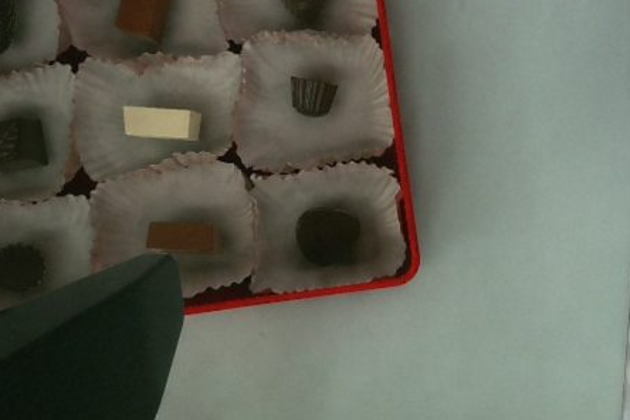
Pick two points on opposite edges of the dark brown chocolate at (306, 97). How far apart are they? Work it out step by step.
Actual span: about 2.1 cm
Endpoints: (291, 94), (331, 102)
Apparent span = sqrt((331 - 291)^2 + (102 - 94)^2) = 41 px
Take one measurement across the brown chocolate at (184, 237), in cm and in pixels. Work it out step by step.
Actual span: about 3.7 cm
Endpoints: (147, 236), (221, 239)
Apparent span = sqrt((221 - 147)^2 + (239 - 236)^2) = 74 px
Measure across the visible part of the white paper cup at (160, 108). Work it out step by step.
Actual span: about 5.7 cm
Endpoints: (158, 59), (163, 170)
Apparent span = sqrt((163 - 158)^2 + (170 - 59)^2) = 111 px
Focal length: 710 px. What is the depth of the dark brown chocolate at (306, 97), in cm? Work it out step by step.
Distance from the camera = focal length * actual span / apparent span = 710 * 2.1 / 41 = 36.4 cm
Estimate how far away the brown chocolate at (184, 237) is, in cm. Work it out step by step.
Distance from the camera = focal length * actual span / apparent span = 710 * 3.7 / 74 = 35.5 cm
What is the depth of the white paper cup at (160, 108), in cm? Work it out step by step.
Distance from the camera = focal length * actual span / apparent span = 710 * 5.7 / 111 = 36.5 cm
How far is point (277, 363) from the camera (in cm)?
39.1
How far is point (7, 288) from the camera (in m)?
0.365
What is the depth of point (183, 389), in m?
0.390
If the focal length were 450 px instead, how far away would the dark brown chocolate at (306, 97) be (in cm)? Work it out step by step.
Distance from the camera = focal length * actual span / apparent span = 450 * 2.1 / 41 = 23.0 cm
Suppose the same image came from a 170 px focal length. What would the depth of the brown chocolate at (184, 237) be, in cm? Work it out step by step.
Distance from the camera = focal length * actual span / apparent span = 170 * 3.7 / 74 = 8.5 cm
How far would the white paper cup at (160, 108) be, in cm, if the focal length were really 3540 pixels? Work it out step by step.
Distance from the camera = focal length * actual span / apparent span = 3540 * 5.7 / 111 = 181.8 cm
